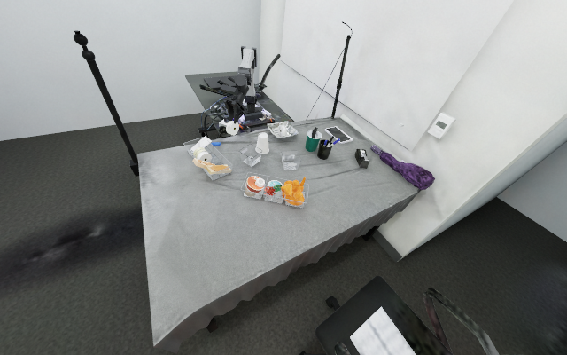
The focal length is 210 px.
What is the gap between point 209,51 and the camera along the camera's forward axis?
8.406 ft

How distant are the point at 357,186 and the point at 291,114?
1.603 metres

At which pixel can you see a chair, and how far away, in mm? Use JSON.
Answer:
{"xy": [399, 311], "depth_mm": 1012}

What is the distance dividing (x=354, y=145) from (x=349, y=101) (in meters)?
0.409

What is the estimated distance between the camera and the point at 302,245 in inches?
35.77

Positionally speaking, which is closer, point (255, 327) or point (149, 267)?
point (149, 267)

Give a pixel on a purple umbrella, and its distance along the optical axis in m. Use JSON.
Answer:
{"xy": [424, 182], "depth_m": 1.212}

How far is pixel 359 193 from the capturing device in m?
1.174

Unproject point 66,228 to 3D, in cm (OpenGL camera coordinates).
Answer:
(-164.5, -38.7, -158.2)

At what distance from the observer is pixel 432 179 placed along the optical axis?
1206 mm

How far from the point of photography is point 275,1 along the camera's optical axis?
2217mm

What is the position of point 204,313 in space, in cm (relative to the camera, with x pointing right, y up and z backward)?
(-29.3, -50.2, -77.0)

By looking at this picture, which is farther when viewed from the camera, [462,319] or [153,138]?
[153,138]

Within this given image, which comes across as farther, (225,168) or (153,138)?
(153,138)

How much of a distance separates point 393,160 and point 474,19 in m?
0.745

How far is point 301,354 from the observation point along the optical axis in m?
1.173

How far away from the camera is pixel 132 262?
1465 millimetres

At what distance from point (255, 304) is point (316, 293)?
42.6cm

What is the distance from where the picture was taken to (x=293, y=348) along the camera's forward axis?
4.033 ft
